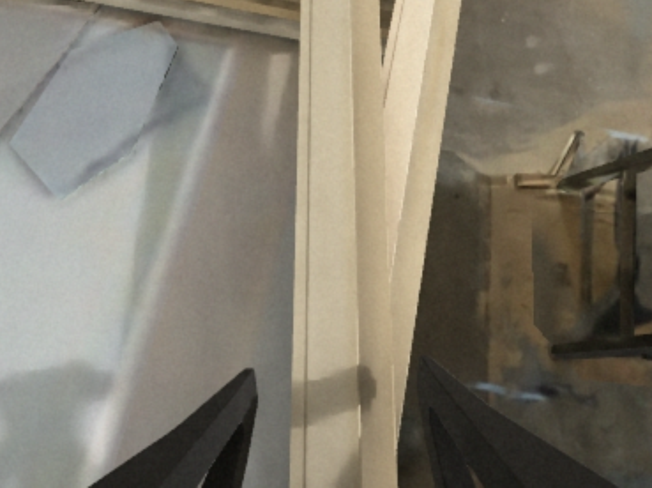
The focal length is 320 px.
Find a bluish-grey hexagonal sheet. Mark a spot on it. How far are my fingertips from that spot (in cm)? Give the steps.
Where the fingertips would meet: at (337, 377), depth ~ 10.5 cm
Bluish-grey hexagonal sheet: at (126, 71), depth ~ 22.7 cm
Ahead = object depth - fingertip depth = 22.7 - 10.5 = 12.2 cm
Right of the fingertips ~ -15.7 cm
Down from the fingertips ~ -16.0 cm
Distance = sqrt(ahead**2 + right**2 + down**2) = sqrt(12.2**2 + (-15.7)**2 + (-16.0)**2) = 25.5 cm
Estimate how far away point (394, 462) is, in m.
0.112
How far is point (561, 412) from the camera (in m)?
0.976
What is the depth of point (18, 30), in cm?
23.1
